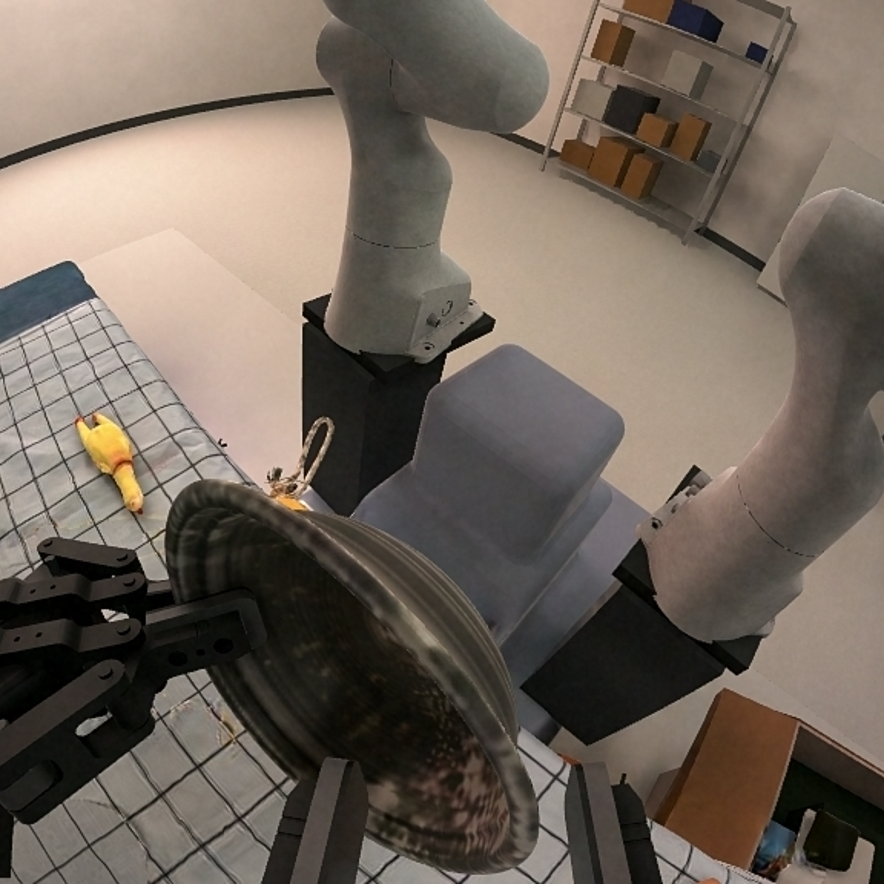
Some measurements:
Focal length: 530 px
Query: Side offset from my fingertips to the yellow tape measure in meters? Use a full sentence.
Result: The lateral shift required before the jaws line up with the yellow tape measure is 0.180 m to the left.
Query: Depth reading at the yellow tape measure in meters? Use a full sentence.
Result: The distance from the camera to the yellow tape measure is 0.448 m.
Query: Compute the distance along the gripper's forward axis from the finger tips to the bowl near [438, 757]. Report lengths in meters. Use a full sentence.
Result: Counting only the direction the gripper points, the bowl is ahead of the jaw tips by 0.042 m.
Query: Sideways adjustment for the bowl in meters? Use a full sentence.
Result: Laterally, the bowl lies away from the gripper tips by 0.011 m to the left.
Query: Looking at the image, does pixel [809, 438] sit to the right of the end effector? Answer yes or no.
Result: yes
Query: How far must the end effector move forward until its tips are level with pixel [809, 438] in meters? Use a full sentence.
Result: In the pointing direction, the distance still to close between the jaws and pixel [809, 438] is 0.239 m.
